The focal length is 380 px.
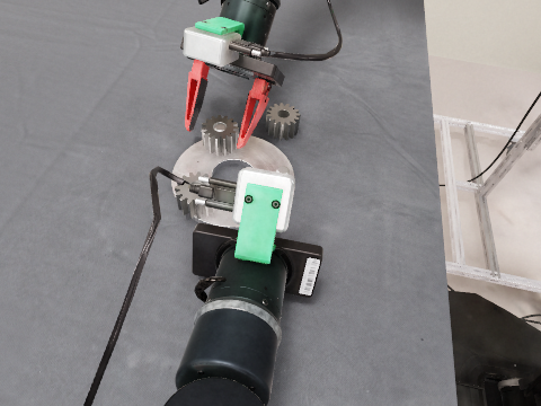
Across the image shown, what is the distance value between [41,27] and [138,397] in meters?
0.583

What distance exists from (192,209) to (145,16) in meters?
0.430

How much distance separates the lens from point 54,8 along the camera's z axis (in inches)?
25.05

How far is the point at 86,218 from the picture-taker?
1.291 feet

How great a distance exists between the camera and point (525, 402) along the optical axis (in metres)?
0.791

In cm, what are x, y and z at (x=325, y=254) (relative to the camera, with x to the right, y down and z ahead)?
(5.5, 5.2, 38.7)

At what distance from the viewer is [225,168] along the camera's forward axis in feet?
1.469

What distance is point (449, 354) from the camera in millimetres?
335

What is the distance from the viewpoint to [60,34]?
591 mm

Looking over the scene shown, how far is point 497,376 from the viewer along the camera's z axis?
89.4 cm

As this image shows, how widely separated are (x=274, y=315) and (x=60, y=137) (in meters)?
0.359

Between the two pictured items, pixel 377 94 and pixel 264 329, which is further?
pixel 377 94

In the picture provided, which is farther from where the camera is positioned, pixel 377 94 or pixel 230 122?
pixel 377 94

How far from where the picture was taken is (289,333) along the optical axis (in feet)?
1.105

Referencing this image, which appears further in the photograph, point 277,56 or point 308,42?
point 308,42

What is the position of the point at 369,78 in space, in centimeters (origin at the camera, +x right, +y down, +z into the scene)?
(14.8, -18.7, 57.5)

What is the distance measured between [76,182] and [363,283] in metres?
0.324
